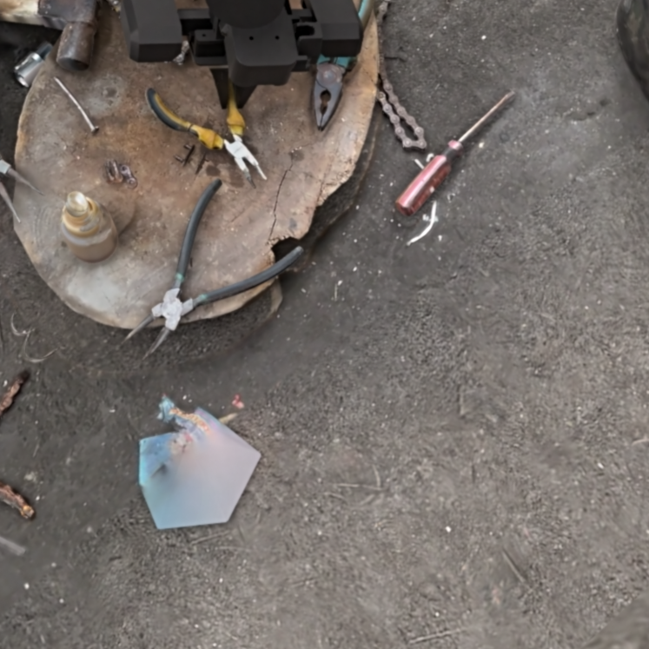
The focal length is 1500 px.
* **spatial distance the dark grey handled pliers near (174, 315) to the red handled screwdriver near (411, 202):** 0.23 m.
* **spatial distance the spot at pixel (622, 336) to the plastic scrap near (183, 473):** 0.39 m.
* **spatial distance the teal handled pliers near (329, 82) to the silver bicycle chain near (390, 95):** 0.08 m.
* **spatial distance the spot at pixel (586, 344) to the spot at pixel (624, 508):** 0.14 m.
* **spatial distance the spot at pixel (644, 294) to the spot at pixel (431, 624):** 0.34 m.
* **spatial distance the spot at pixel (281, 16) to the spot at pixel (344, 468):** 0.38 m.
